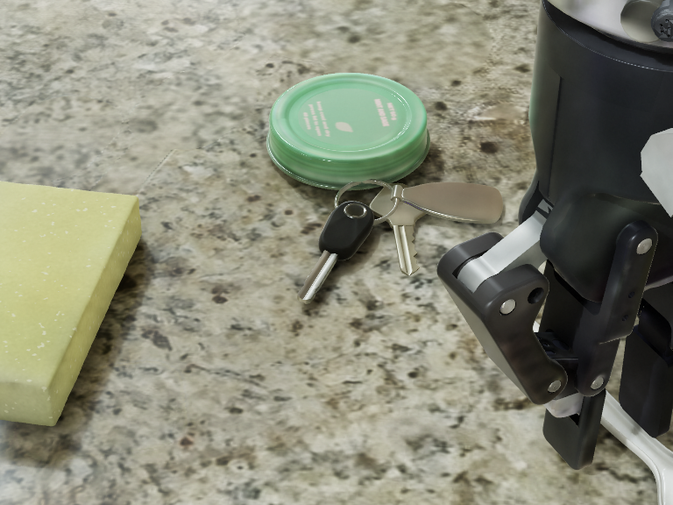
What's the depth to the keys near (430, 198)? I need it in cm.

67.7 centimeters.

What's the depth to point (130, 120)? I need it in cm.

73.2 centimeters.

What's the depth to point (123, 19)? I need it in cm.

79.9 centimeters.

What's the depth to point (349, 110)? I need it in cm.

70.9 centimeters.

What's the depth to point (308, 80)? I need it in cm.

72.6 centimeters.

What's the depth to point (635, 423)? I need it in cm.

57.5 centimeters.

